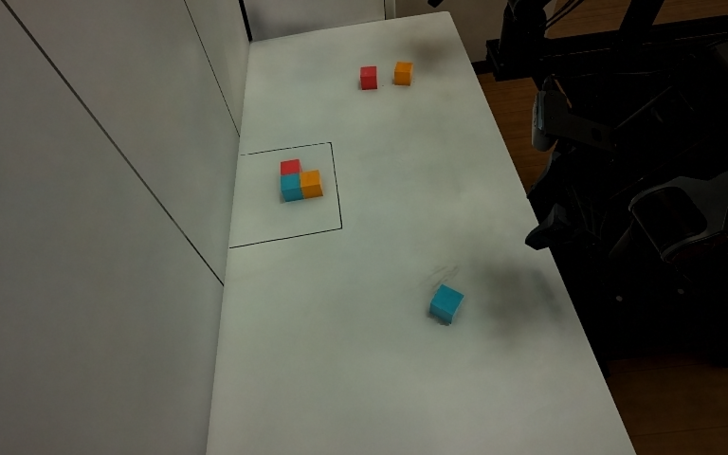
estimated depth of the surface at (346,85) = 1051 mm
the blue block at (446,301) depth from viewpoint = 651 mm
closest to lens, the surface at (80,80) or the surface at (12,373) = the surface at (12,373)
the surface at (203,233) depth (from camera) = 684 mm
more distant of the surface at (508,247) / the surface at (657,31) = the surface at (657,31)
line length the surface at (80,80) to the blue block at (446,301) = 555 mm
